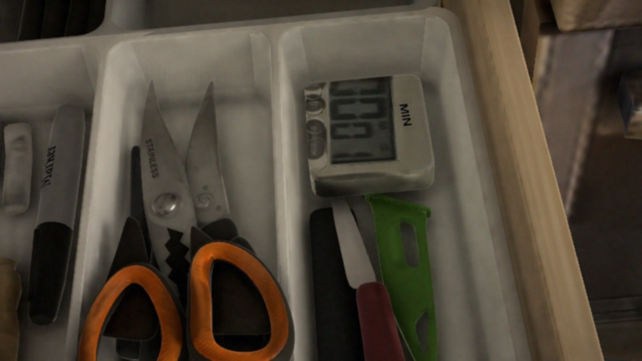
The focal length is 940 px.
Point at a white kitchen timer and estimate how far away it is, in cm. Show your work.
Pixel: (359, 117)
Edge pixels: (307, 141), (429, 130)
Size in the image = sqrt((429 - 307)^2 + (141 - 130)^2) = 122 px
Physical size: about 6.3 cm
Depth = focal length * physical size / size in the image = 940 * 6.3 / 122 = 48.5 cm
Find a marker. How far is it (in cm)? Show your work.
Pixel: (63, 134)
Edge pixels: (37, 211), (74, 217)
Size in the image = sqrt((74 - 37)^2 + (217 - 211)^2) = 37 px
Physical size: about 1.9 cm
Depth = focal length * physical size / size in the image = 940 * 1.9 / 37 = 48.3 cm
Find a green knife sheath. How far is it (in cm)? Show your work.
Pixel: (408, 292)
Edge pixels: (382, 281), (431, 271)
Size in the image = sqrt((431 - 382)^2 + (281 - 271)^2) = 50 px
Physical size: about 2.4 cm
Depth = focal length * physical size / size in the image = 940 * 2.4 / 50 = 45.1 cm
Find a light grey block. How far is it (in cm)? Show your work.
Pixel: (21, 191)
Edge pixels: (5, 168), (31, 169)
Size in the image = sqrt((31 - 5)^2 + (169 - 168)^2) = 26 px
Physical size: about 1.4 cm
Depth = focal length * physical size / size in the image = 940 * 1.4 / 26 = 50.6 cm
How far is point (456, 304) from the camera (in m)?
0.45
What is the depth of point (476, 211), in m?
0.45
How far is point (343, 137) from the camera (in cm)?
48.6
